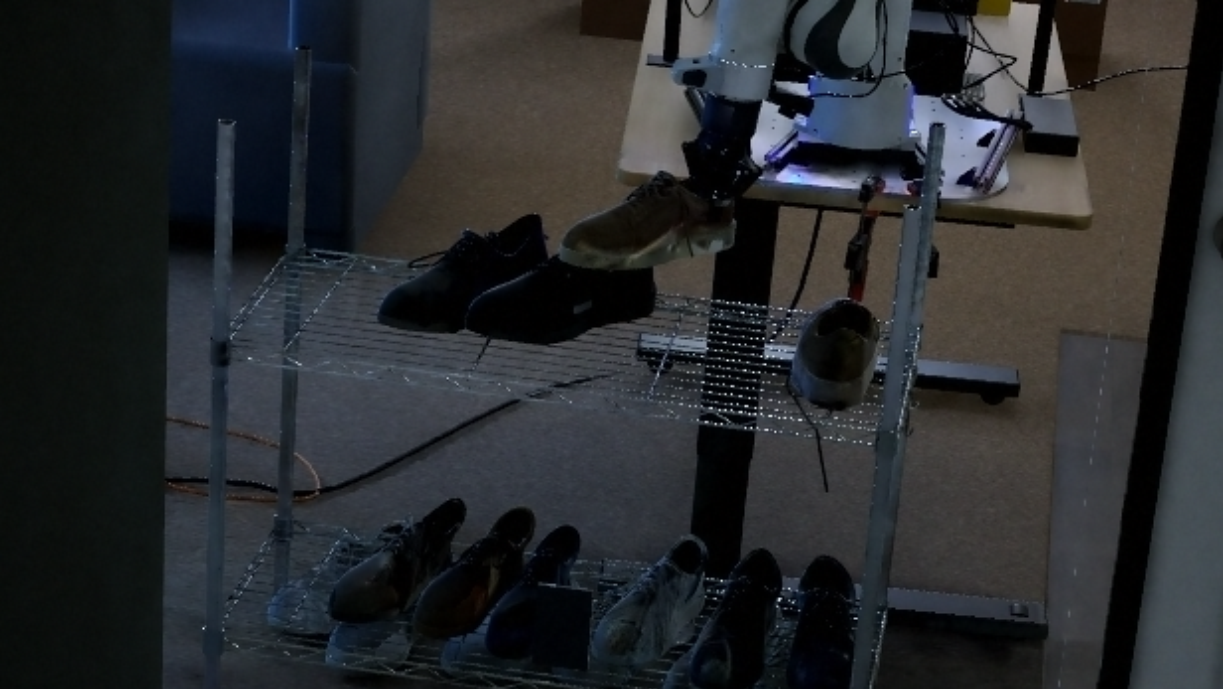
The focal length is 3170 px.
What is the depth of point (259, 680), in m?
4.585
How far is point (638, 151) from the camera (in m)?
4.615
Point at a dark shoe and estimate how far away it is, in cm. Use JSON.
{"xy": [822, 650], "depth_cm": 432.8}
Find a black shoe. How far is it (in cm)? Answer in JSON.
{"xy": [481, 259], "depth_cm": 434.8}
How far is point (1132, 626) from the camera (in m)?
4.048
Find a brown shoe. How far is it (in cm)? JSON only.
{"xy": [646, 229], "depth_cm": 419.6}
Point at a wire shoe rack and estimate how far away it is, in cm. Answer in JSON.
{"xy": [874, 594], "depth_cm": 418.5}
